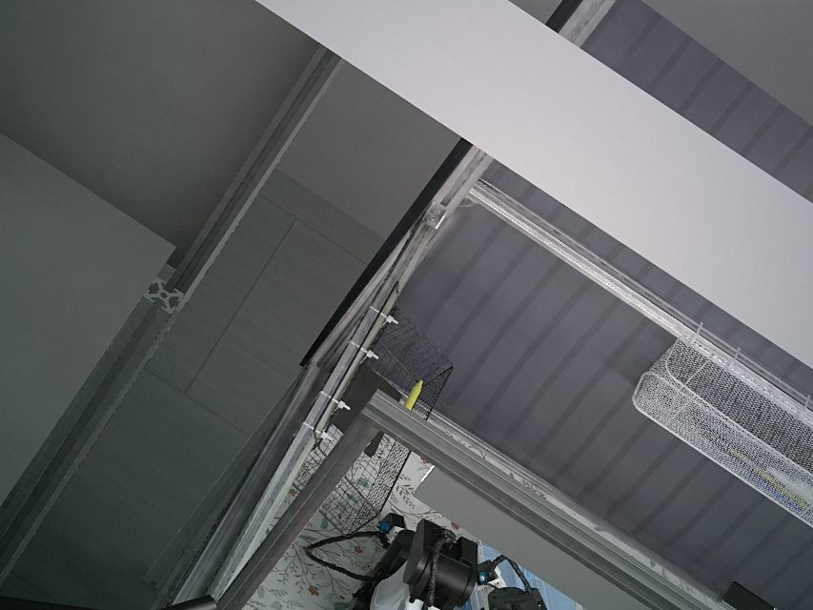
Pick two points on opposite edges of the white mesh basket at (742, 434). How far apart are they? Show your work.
Physical size ≈ 15.0 cm
Edges: (732, 473), (784, 396)
Size in the image = √((784 − 732)² + (473 − 396)²) = 93 px
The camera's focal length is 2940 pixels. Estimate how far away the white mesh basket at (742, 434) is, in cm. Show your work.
Distance = focal length × physical size / size in the image = 2940 × 15.0 / 93 = 474.2 cm
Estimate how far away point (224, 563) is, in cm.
405.3
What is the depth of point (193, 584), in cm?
456.1
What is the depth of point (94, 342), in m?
4.704
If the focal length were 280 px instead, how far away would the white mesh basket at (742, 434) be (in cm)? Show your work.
Distance = focal length × physical size / size in the image = 280 × 15.0 / 93 = 45.2 cm
